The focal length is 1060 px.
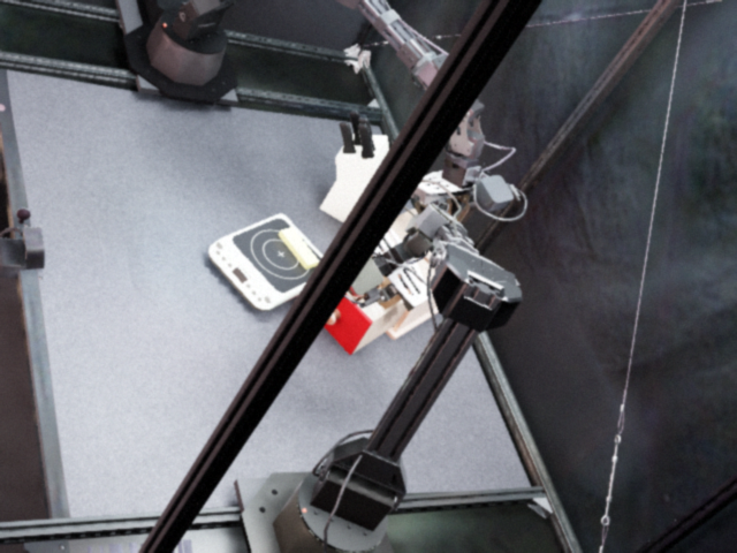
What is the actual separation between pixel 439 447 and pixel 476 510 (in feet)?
0.368

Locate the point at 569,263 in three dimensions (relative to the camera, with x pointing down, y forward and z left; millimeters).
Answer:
(-21, 1676, -319)

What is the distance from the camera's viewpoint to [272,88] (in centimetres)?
204.6

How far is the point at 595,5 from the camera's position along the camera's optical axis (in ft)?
5.429

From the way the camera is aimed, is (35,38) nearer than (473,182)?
No

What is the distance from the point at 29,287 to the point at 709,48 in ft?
3.289

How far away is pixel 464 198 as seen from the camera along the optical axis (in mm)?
1724

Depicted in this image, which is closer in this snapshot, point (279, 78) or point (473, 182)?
point (473, 182)

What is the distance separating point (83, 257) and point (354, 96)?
78.4 centimetres

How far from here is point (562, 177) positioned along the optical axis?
1.701 metres

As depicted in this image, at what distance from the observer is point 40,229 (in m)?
1.500

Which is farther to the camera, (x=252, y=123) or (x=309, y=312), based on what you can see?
(x=252, y=123)

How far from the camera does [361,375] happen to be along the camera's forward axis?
165.3 cm

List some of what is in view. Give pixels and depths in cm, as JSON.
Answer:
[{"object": "yellow block", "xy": [303, 254], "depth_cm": 170.7}]

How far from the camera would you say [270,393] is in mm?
801

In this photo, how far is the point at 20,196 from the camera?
1.587 m

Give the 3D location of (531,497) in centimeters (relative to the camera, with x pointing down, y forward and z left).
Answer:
(33.8, 161.6, -24.9)

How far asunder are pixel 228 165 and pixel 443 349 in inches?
30.63
